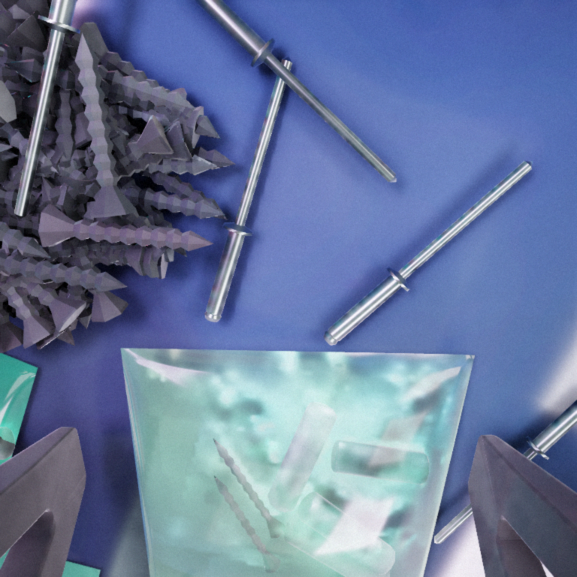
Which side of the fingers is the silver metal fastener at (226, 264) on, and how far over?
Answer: Left by 0.9cm
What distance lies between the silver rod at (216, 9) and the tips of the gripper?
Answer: 8.0cm
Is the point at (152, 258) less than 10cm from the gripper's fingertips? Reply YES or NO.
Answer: YES
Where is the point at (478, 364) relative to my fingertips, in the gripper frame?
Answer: Right by 4.0cm, then up by 1.3cm, then forward by 1.2cm
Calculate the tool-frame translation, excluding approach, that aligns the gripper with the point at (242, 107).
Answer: Left by 0.6cm, then up by 6.2cm
